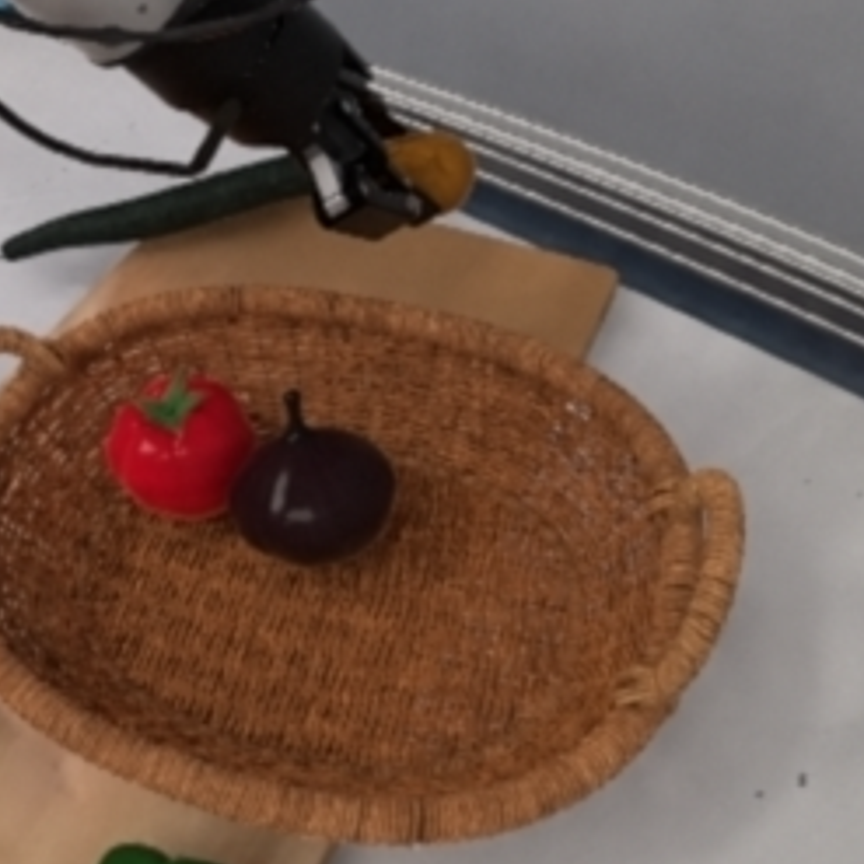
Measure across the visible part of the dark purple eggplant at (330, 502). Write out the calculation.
True span ≈ 7.7 cm
Opposite edges: (251, 454), (383, 534)
Apparent span = √((383 - 251)² + (534 - 454)²) = 154 px
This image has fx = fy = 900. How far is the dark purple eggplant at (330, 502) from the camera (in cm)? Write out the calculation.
Distance from the camera = focal length × true span / apparent span = 900 × 7.7 / 154 = 45.0 cm
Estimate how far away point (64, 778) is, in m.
0.372
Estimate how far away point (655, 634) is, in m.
0.355
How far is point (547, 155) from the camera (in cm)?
85.3
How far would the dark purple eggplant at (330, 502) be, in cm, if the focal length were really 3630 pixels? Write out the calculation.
Distance from the camera = focal length × true span / apparent span = 3630 × 7.7 / 154 = 181.5 cm
